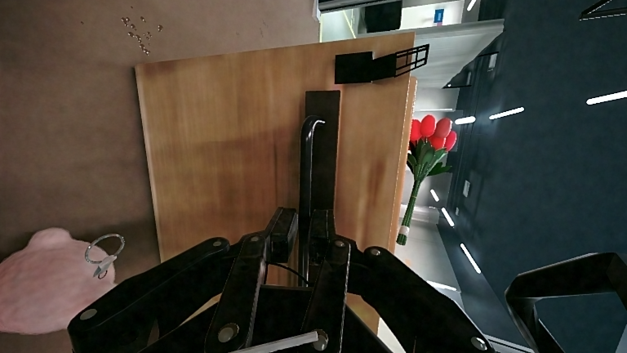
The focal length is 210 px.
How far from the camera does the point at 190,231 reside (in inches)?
10.71

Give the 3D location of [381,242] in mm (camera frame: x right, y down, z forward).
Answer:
(59, 56, 178)

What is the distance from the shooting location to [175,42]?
302 millimetres

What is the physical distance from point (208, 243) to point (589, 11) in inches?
38.80

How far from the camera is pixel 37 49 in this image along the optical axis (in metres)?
0.190

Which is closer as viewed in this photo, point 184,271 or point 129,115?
point 184,271

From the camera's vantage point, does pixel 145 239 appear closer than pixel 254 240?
No

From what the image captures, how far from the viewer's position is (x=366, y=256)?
104mm

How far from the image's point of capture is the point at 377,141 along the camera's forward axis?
0.163 m

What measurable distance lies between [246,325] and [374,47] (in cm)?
17.7

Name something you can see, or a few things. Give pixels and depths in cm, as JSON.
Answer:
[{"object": "red tulip bouquet", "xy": [423, 131], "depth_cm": 48.9}]

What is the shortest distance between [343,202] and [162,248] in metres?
0.288

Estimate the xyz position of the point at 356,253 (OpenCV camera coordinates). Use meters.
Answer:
(0.023, 0.041, 0.111)

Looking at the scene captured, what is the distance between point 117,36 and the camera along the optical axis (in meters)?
0.241

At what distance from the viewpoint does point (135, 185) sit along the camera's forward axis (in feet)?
0.902

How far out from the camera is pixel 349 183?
0.586ft

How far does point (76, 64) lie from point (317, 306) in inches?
12.87

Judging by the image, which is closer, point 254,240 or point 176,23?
point 254,240
